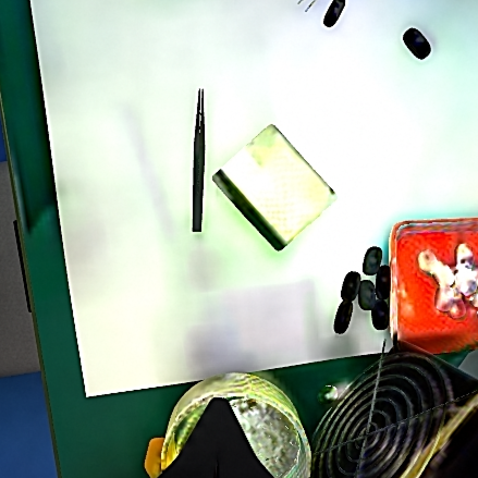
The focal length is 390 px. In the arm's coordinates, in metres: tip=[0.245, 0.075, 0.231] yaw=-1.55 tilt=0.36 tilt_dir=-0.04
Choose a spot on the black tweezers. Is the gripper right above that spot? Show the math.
Black tweezers: at (197, 154)
Spot straight below the gripper: (217, 325)
Error right in the image ≈ -0.015 m
Error up in the image ≈ 0.113 m
Image right, in the arm's axes = (cos(yaw), sin(yaw)) = (cos(-1.55), sin(-1.55)) = (0.021, -1.000)
Image up, in the arm's axes = (-sin(yaw), cos(yaw)) = (1.000, 0.021)
Move = error right · image right + error up · image up = -0.015 · (0.021, -1.000) + 0.113 · (1.000, 0.021) = (0.113, 0.017) m
New position = tip + move = (0.245, 0.075) + (0.113, 0.017) = (0.358, 0.092) m
Distance to move = √(0.113² + 0.017²) = 0.114 m
Lined up (within 0.02 m)? 0.114 ≥ 0.02, so no
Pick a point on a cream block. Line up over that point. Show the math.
Cream block: at (286, 197)
Spot straight below the gripper: (217, 325)
Error right in the image ≈ 0.043 m
Error up in the image ≈ 0.084 m
Image right, in the arm's axes = (cos(yaw), sin(yaw)) = (cos(-1.55), sin(-1.55)) = (0.021, -1.000)
Image up, in the arm's axes = (-sin(yaw), cos(yaw)) = (1.000, 0.021)
Move = error right · image right + error up · image up = 0.043 · (0.021, -1.000) + 0.084 · (1.000, 0.021) = (0.085, -0.041) m
New position = tip + move = (0.245, 0.075) + (0.085, -0.041) = (0.330, 0.034) m
Distance to move = √(0.085² + (-0.041)²) = 0.094 m
Lined up already (within 0.02 m)? 0.094 ≥ 0.02, so no
